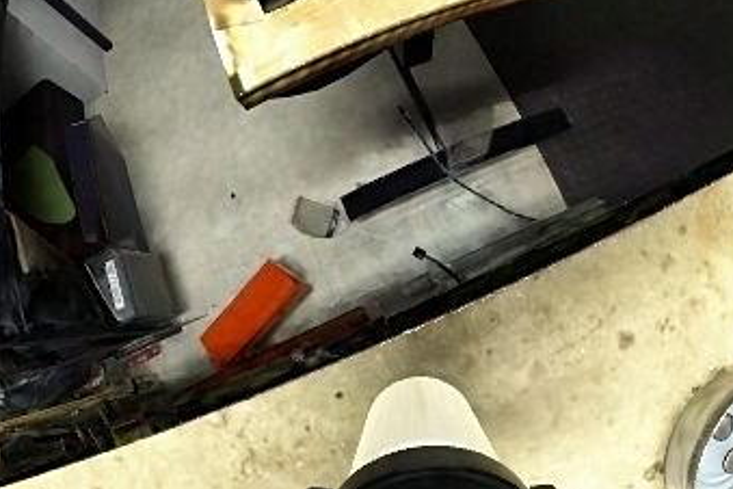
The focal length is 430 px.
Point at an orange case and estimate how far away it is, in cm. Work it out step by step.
Pixel: (234, 334)
Edge pixels: (234, 298), (269, 330)
Apparent size = sqrt((269 - 234)^2 + (330 - 298)^2) = 47 px
Real size: about 12.0 cm
Distance = focal length * real size / apparent size = 430 * 12.0 / 47 = 109.8 cm
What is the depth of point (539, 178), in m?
1.135
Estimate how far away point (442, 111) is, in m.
1.146
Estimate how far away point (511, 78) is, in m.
1.150
